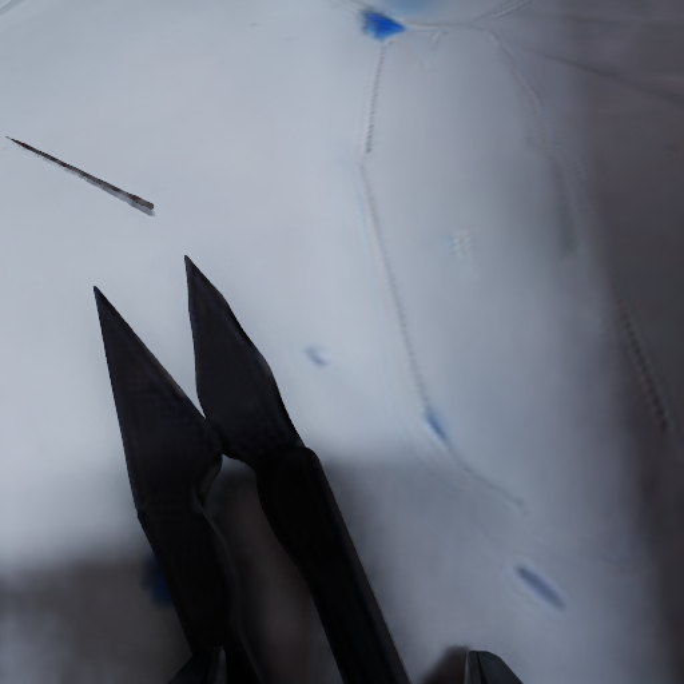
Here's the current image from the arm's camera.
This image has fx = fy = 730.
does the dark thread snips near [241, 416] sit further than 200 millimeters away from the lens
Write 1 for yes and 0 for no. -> 0
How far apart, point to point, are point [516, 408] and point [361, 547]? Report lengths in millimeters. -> 34 millimeters
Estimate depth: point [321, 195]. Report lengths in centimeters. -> Somewhere near 14.8 centimeters.
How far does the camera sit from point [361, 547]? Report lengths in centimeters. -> Looks like 10.9 centimeters.
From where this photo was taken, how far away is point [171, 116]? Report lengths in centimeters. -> Looks like 16.3 centimeters.
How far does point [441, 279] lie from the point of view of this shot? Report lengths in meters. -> I'd say 0.135 meters.
